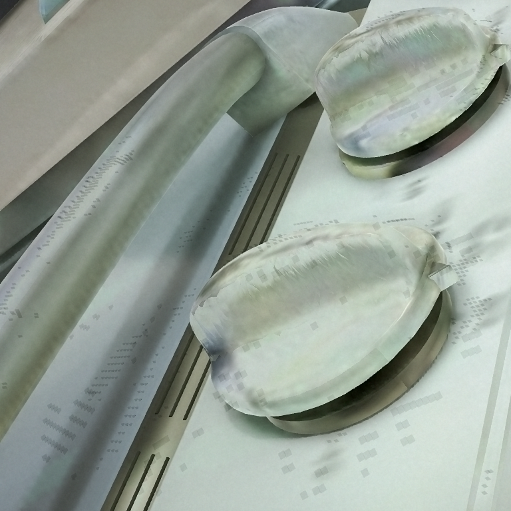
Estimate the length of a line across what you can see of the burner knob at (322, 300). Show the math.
Real span ≈ 4.1 cm
Opposite edges: (295, 231), (367, 416)
Apparent span = √((367 − 295)² + (416 − 231)²) = 199 px
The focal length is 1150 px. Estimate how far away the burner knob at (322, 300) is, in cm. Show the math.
Distance from the camera = focal length × real span ÷ apparent span = 1150 × 4.1 ÷ 199 = 23.7 cm
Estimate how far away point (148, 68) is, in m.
0.525
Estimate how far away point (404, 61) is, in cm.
30.4
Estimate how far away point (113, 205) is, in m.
0.309
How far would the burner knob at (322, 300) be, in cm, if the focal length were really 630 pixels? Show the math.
Distance from the camera = focal length × real span ÷ apparent span = 630 × 4.1 ÷ 199 = 13.0 cm
